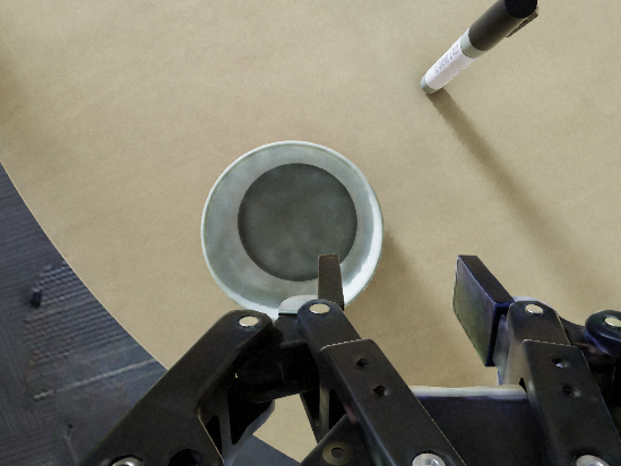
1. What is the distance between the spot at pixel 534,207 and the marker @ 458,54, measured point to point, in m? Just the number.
0.141
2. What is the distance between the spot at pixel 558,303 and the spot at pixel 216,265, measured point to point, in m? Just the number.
0.247
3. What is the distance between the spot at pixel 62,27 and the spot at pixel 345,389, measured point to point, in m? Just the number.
0.329
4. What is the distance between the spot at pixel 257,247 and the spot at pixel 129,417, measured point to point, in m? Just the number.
0.236
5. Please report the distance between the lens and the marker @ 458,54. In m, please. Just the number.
0.235
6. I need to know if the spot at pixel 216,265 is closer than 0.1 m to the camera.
No.
